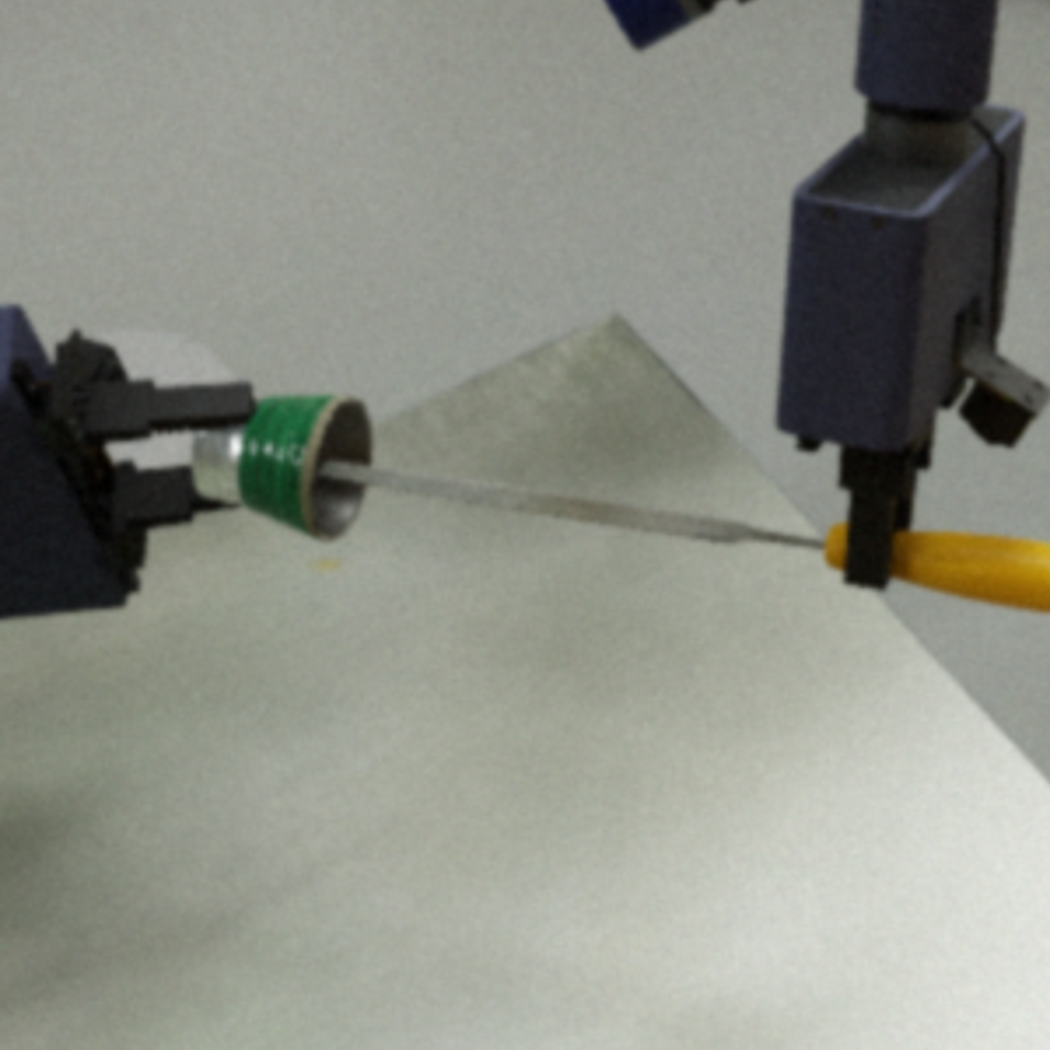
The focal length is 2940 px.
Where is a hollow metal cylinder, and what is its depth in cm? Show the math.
Position in the image: (295, 491)
Edges: (281, 395), (281, 525)
Apparent size = 525 − 395 = 130 px
True size ≈ 5.0 cm
Depth = focal length × true size ÷ apparent size = 2940 × 5.0 ÷ 130 = 113.1 cm
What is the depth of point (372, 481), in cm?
113.1
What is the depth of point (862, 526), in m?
1.068
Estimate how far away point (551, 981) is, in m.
1.200
